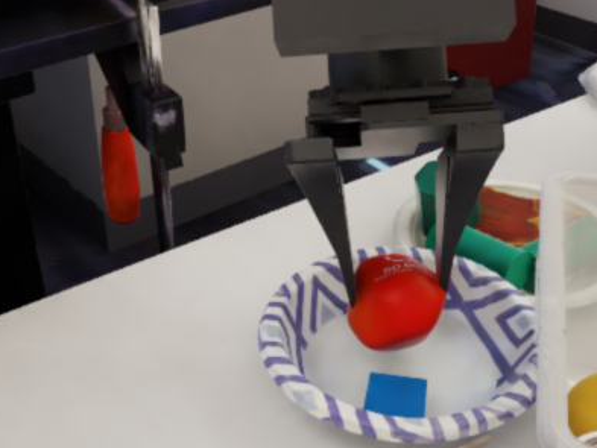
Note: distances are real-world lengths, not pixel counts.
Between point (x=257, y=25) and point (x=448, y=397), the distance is 153.4 cm.
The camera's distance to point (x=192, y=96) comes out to 185.8 cm.
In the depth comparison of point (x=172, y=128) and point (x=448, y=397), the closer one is point (x=448, y=397).
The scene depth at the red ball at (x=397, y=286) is 44.2 cm.
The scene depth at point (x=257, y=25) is 189.1 cm.
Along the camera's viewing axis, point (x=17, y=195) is 61.9 cm out.
